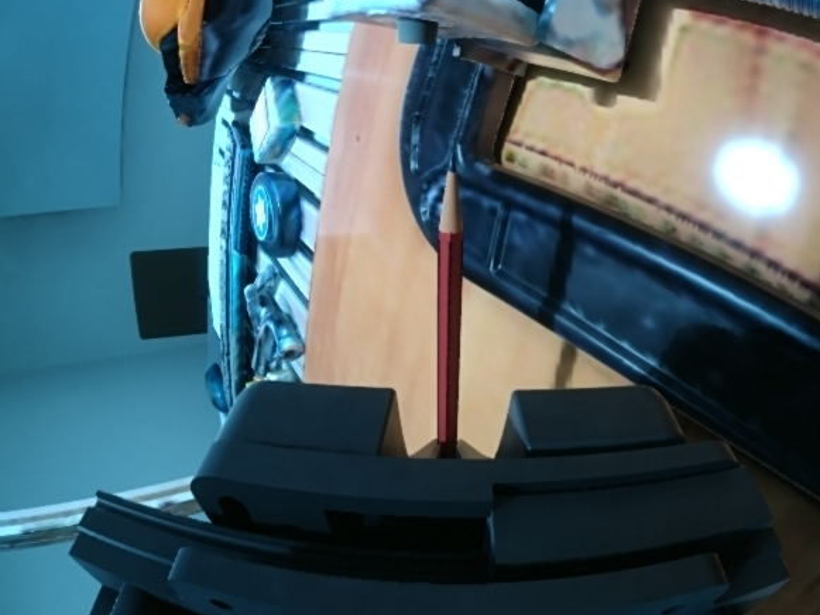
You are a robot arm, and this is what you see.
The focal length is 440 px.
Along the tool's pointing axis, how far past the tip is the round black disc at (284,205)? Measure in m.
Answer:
0.213 m.
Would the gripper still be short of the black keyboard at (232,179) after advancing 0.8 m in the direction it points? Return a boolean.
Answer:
False
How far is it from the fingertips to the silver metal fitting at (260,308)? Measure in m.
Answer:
0.314 m.
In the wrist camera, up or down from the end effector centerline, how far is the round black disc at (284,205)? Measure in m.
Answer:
Up 0.023 m.
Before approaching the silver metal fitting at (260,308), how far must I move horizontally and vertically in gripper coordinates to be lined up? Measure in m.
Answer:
Left 0.187 m, down 0.090 m.
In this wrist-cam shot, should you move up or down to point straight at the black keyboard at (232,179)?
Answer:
Up.
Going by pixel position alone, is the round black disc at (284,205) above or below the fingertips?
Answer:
Above.
